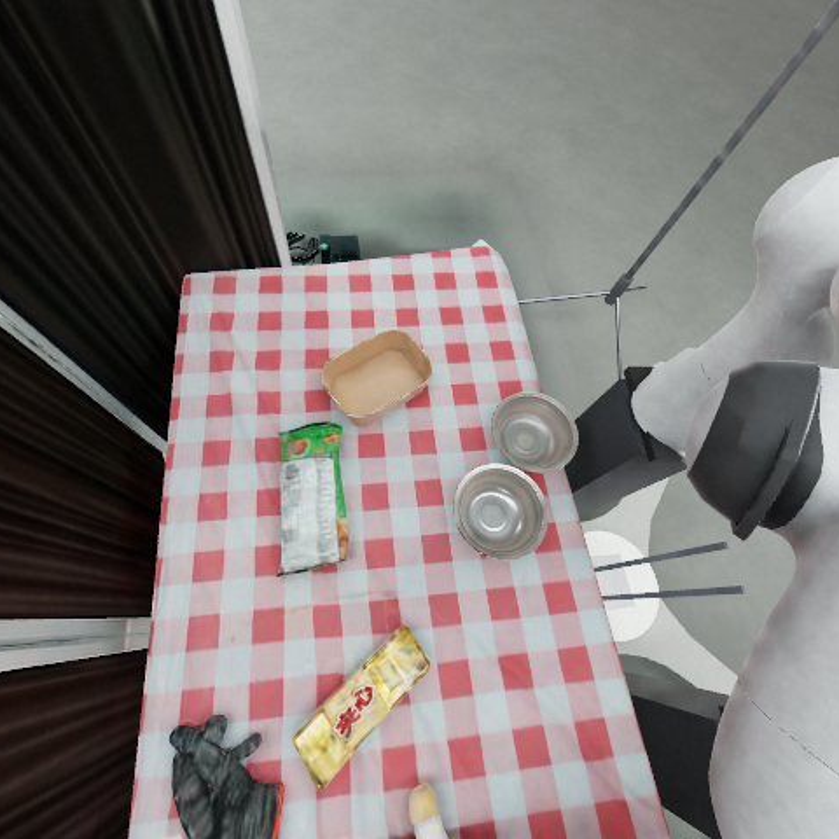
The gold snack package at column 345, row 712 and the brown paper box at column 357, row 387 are 17.3 inches apart.
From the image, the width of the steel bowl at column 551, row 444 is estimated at 5.2 inches.
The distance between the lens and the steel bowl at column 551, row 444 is 26.6 inches.
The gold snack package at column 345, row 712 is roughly 2.3 inches across.
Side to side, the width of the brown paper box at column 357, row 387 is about 6.5 inches.
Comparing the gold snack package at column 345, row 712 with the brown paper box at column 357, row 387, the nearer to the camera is the gold snack package.
